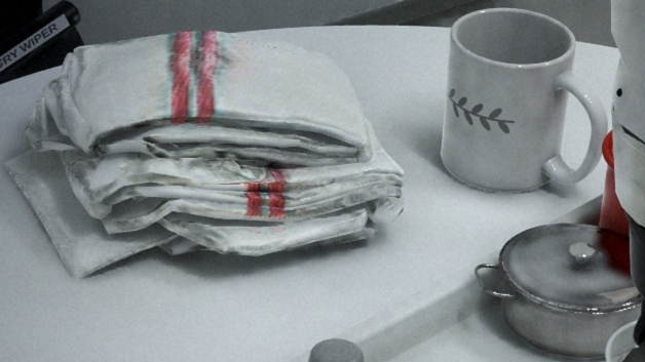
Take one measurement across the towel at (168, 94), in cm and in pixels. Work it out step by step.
Physical span ≈ 20.5 cm
Edges: (43, 91), (359, 101)
Apparent span = sqrt((359 - 43)^2 + (101 - 91)^2) = 316 px
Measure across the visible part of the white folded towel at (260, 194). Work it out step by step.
Physical span ≈ 22.9 cm
Edges: (38, 215), (402, 181)
Apparent span = sqrt((402 - 38)^2 + (215 - 181)^2) = 366 px
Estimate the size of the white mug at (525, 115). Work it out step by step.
Physical span ≈ 12.1 cm
Edges: (520, 191), (534, 12)
Apparent span = sqrt((534 - 520)^2 + (191 - 12)^2) = 180 px
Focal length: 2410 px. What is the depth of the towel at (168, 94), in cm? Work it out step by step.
Distance = focal length * physical span / apparent span = 2410 * 20.5 / 316 = 156.3 cm
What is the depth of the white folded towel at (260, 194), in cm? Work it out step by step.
Distance = focal length * physical span / apparent span = 2410 * 22.9 / 366 = 150.8 cm
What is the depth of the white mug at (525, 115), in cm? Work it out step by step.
Distance = focal length * physical span / apparent span = 2410 * 12.1 / 180 = 162.0 cm
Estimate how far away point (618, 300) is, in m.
1.411
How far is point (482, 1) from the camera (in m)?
2.251
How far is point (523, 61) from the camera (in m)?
1.618
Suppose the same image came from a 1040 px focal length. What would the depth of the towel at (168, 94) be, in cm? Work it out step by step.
Distance = focal length * physical span / apparent span = 1040 * 20.5 / 316 = 67.5 cm
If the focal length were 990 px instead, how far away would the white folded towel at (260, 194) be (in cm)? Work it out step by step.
Distance = focal length * physical span / apparent span = 990 * 22.9 / 366 = 61.9 cm
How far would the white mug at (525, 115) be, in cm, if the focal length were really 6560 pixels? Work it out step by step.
Distance = focal length * physical span / apparent span = 6560 * 12.1 / 180 = 441.0 cm
